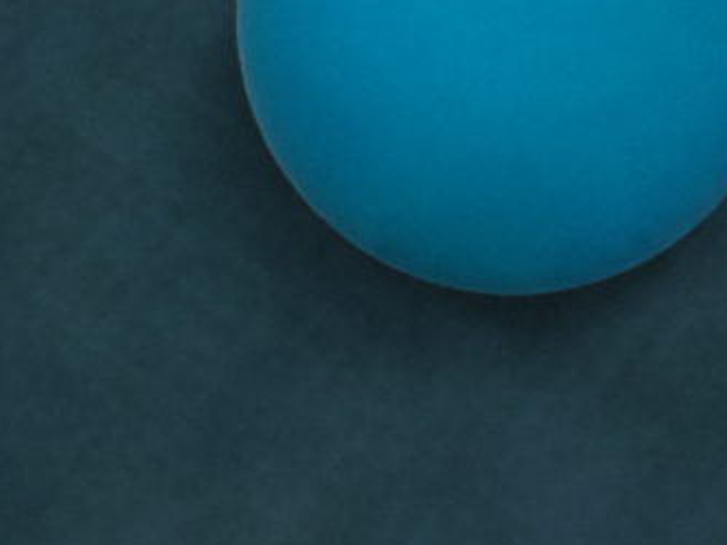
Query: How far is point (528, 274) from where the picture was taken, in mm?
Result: around 285 mm
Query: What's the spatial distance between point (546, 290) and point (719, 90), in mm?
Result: around 33 mm
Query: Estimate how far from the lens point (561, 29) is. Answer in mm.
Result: around 265 mm
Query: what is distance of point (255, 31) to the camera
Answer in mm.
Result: around 284 mm
